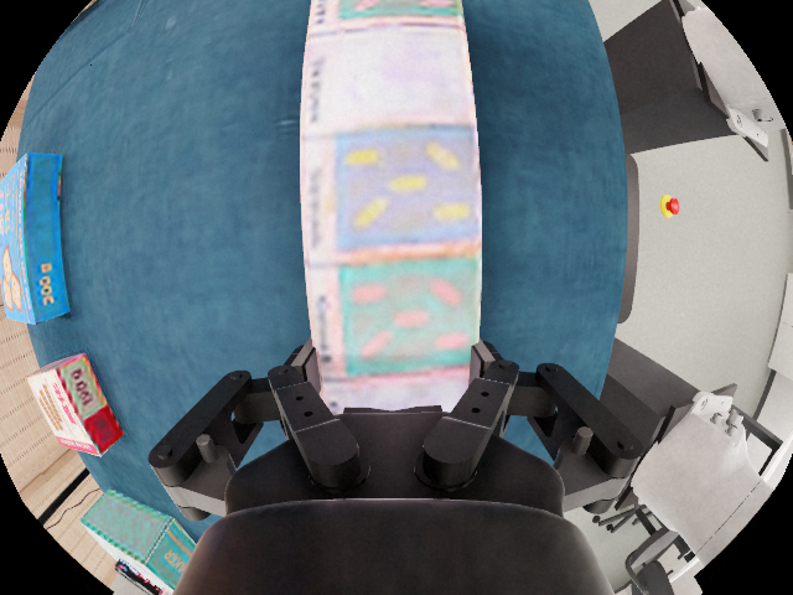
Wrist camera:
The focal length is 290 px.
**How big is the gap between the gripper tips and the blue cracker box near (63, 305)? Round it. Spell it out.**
fourteen inches

